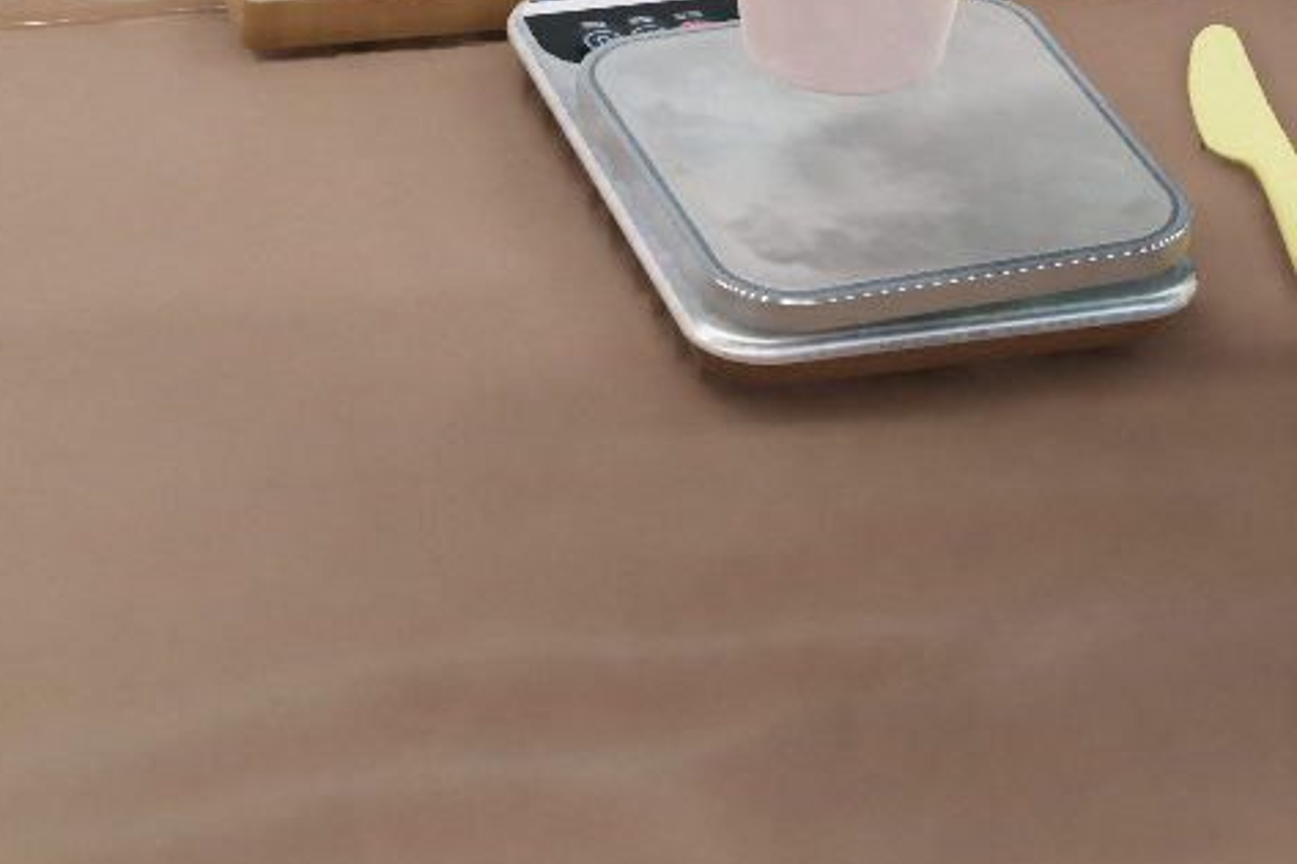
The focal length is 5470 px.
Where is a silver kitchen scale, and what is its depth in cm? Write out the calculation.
Location: (1018, 141)
Endpoints: (600, 193), (1135, 134)
Span in the image = √((1135 - 600)² + (193 - 134)²) = 538 px
Actual span ≈ 14.9 cm
Distance from the camera = focal length · actual span / span in the image = 5470 · 14.9 / 538 = 151.5 cm
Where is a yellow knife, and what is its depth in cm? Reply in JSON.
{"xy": [1218, 102], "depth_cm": 158.9}
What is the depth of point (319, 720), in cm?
133.0
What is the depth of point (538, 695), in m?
1.340
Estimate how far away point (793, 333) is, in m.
1.447
